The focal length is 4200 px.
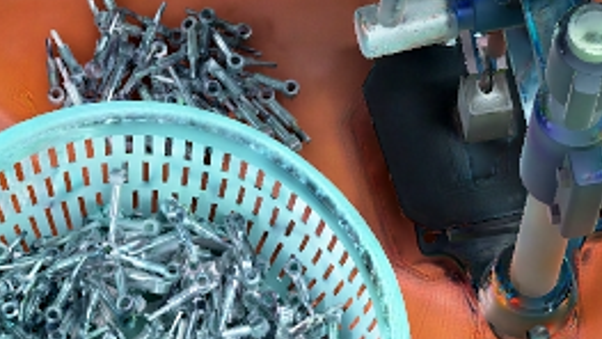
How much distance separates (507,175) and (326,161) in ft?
0.356

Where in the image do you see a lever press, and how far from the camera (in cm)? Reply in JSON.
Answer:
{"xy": [520, 241], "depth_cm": 232.6}

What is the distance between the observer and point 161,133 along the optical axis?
2371 mm

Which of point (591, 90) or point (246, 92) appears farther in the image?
point (246, 92)

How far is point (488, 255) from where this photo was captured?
2.426 meters

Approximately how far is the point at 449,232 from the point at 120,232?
19.0 centimetres

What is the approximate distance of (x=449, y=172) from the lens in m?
2.424

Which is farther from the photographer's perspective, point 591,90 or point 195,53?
point 195,53

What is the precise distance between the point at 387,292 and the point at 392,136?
0.451 feet

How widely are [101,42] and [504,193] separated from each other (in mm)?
253

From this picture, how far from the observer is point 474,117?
239.7cm

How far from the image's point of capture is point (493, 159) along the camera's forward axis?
2.428 metres

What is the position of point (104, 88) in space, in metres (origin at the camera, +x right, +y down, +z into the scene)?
(-0.115, -0.048, 2.456)

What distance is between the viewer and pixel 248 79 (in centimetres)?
246.3

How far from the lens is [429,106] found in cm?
244.0

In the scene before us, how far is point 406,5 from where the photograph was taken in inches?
86.93

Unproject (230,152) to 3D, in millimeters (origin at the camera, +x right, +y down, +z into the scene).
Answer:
(-40, -10, 2370)

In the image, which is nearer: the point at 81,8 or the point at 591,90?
the point at 591,90
